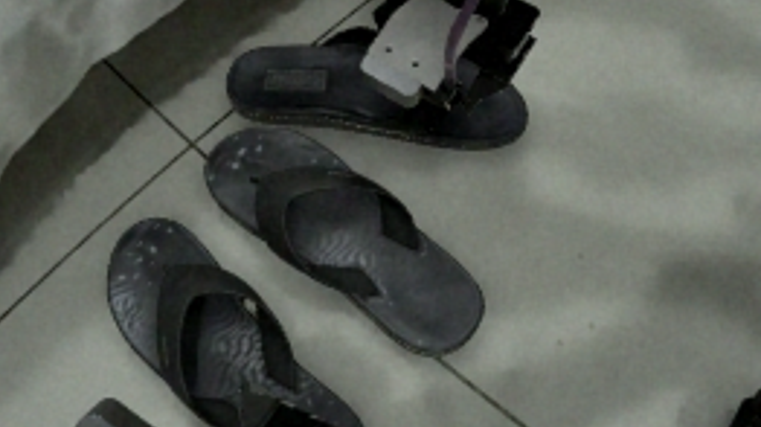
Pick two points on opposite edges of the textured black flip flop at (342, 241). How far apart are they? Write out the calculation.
True span ~ 8.9 cm
Edges: (314, 281), (383, 186)
Span in the image = sqrt((383 - 314)**2 + (281 - 186)**2) = 117 px
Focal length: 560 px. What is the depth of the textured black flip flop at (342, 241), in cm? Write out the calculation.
Depth = focal length * true span / span in the image = 560 * 8.9 / 117 = 42.6 cm
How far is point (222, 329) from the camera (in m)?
0.409
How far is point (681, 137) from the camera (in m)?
0.506
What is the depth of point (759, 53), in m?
0.567
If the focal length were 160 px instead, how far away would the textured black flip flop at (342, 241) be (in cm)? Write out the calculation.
Depth = focal length * true span / span in the image = 160 * 8.9 / 117 = 12.2 cm
